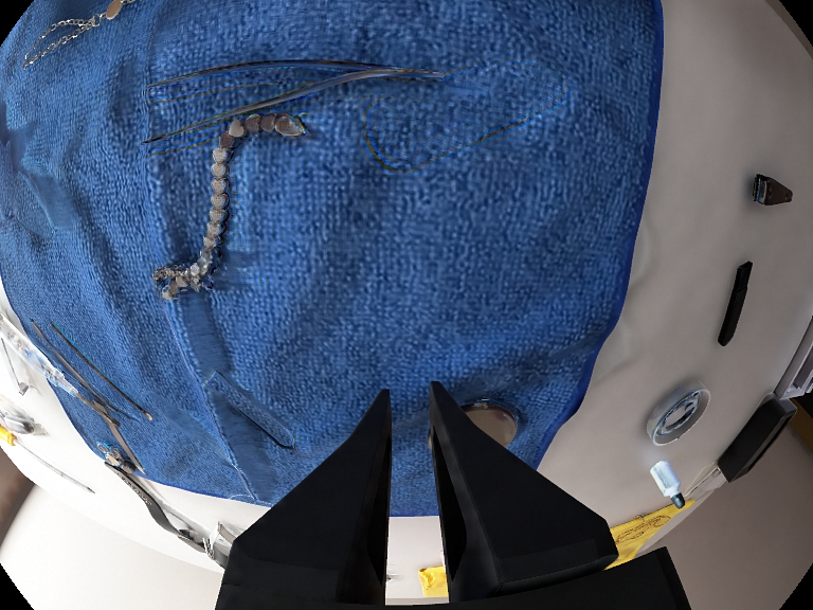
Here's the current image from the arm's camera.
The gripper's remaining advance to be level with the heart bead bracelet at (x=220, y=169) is 0.4 inches.
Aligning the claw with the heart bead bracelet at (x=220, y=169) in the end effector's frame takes 2.2 inches to the left and 3.0 inches up.
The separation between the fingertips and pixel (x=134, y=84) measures 5.8 inches.
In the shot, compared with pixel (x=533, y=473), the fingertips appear higher.
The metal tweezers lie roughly 4.0 inches from the fingertips.
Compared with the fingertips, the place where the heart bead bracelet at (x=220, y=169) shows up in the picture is higher.
